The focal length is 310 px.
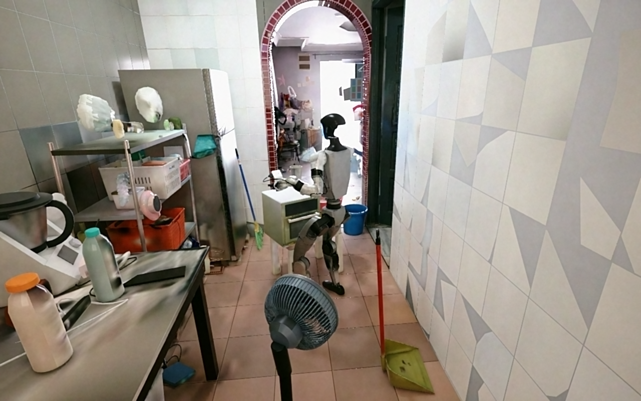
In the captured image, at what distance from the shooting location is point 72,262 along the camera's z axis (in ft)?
3.90

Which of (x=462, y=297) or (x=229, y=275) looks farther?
(x=229, y=275)

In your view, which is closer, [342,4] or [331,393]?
[331,393]

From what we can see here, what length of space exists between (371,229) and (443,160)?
1817 mm

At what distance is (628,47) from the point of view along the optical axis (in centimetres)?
67.1

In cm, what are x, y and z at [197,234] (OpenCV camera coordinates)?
(-96.1, 26.4, 242.2)

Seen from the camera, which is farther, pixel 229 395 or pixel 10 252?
pixel 229 395

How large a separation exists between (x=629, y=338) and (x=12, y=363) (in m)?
1.53

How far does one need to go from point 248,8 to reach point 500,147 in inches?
95.28

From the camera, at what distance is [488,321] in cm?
123.1

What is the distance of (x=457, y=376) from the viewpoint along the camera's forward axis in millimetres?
1497

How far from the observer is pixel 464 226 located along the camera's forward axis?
4.486 feet

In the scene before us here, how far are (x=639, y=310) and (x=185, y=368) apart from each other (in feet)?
6.07

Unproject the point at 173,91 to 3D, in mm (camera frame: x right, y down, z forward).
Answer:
(-1013, -751, 2137)

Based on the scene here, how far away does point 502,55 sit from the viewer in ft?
3.51

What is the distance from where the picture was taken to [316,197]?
5.424 ft

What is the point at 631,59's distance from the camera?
66.7cm
